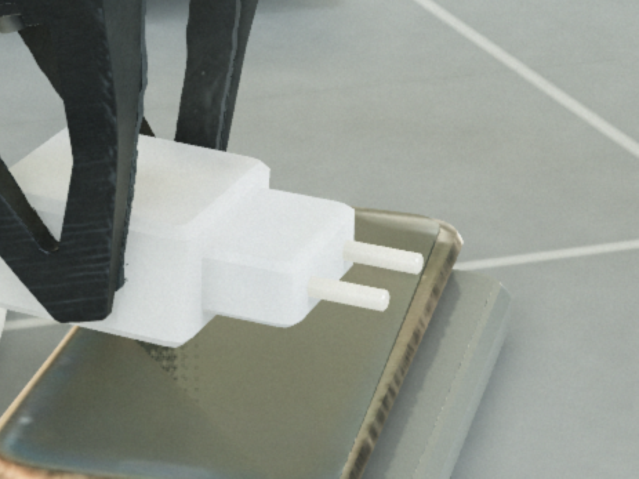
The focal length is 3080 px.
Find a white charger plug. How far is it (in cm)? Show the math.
Pixel: (254, 261)
Edge pixels: (128, 233), (389, 294)
Size in the image = sqrt((389 - 128)^2 + (294 - 233)^2) = 268 px
True size: about 5.0 cm
Distance from the camera = focal length * true size / size in the image = 3080 * 5.0 / 268 = 57.5 cm
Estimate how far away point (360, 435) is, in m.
0.605
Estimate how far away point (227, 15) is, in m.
0.604
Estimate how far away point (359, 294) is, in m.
0.575
